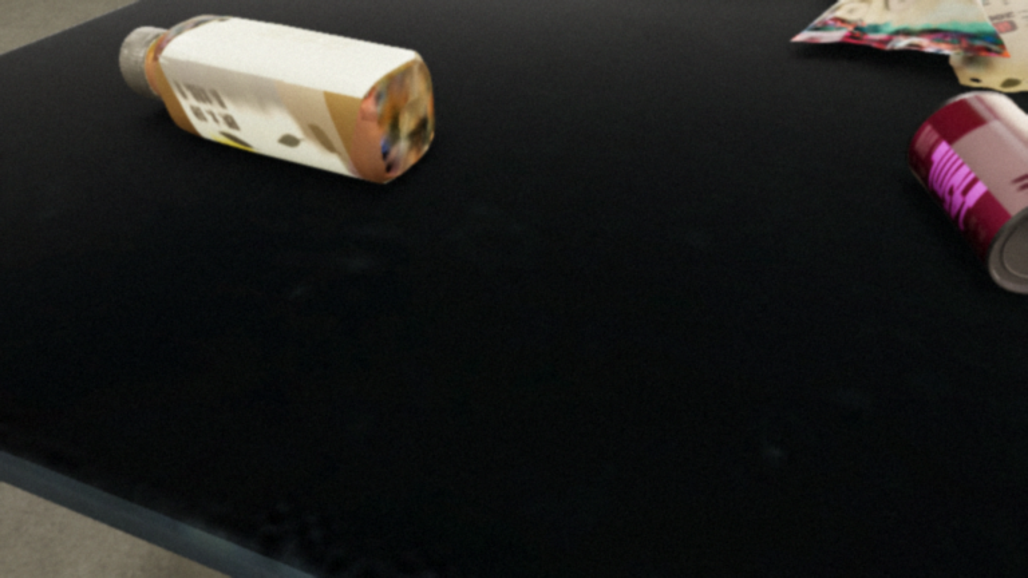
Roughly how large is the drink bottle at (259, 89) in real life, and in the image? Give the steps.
Physical span ≈ 16.9 cm
Edges: (144, 66), (434, 124)
Span in pixels = sqrt((434 - 144)^2 + (124 - 66)^2) = 296 px
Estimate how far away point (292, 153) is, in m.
0.351
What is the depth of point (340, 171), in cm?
34.8
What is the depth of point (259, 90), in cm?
33.3
